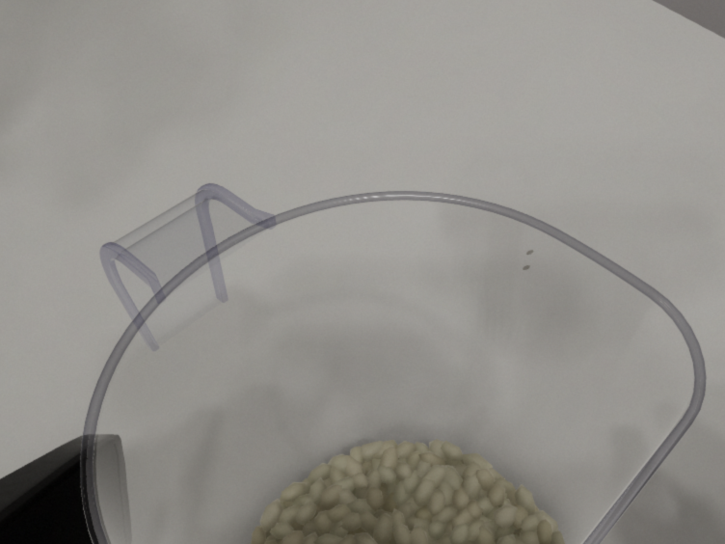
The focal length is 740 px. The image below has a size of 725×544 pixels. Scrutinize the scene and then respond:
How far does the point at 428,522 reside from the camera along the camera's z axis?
139 mm

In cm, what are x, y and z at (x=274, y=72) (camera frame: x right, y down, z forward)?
(-3.2, -7.3, 27.7)

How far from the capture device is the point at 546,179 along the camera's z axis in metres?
0.230

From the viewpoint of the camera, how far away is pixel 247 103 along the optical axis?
0.264 meters

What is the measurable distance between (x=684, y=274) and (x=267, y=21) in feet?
0.627

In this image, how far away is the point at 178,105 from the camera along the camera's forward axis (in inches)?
10.40

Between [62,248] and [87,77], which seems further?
[87,77]

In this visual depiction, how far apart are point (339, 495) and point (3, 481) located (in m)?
0.064

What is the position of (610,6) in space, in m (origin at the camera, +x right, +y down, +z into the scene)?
(0.101, -0.108, 0.304)

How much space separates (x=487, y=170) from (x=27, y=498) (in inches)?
6.86

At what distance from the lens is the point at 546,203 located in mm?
223

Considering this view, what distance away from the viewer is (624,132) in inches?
9.65

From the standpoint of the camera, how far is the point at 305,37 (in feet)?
0.964

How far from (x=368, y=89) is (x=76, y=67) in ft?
0.362

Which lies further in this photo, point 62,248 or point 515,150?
point 515,150

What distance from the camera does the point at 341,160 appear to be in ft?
0.787

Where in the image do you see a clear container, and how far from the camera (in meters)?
(410, 356), 0.133 meters

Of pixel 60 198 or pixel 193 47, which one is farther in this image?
pixel 193 47
